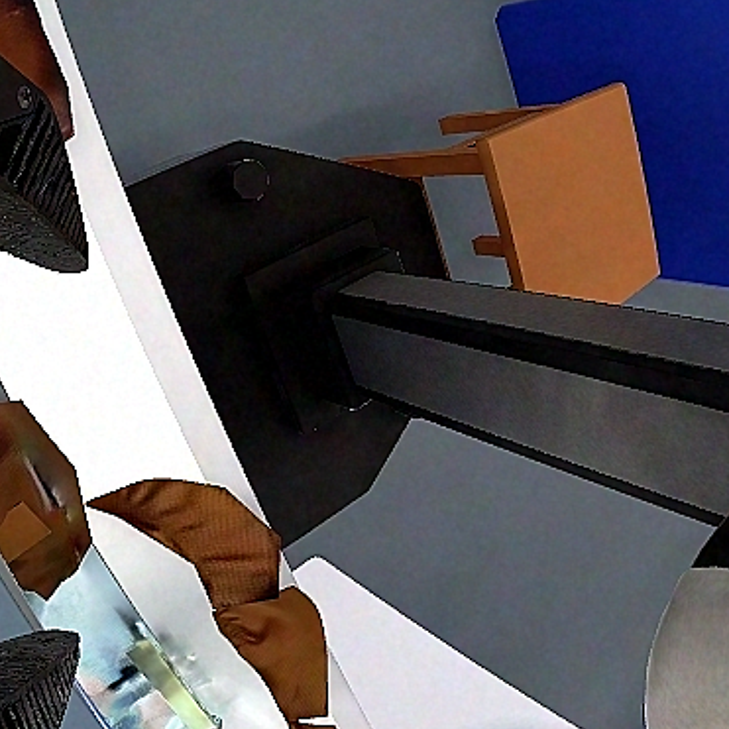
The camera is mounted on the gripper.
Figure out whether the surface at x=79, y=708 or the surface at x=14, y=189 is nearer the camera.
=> the surface at x=14, y=189
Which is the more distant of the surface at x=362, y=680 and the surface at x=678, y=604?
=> the surface at x=362, y=680
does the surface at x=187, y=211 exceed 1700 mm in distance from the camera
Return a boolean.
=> false
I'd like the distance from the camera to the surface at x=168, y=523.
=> 431 mm
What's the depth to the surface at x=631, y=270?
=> 1187 mm
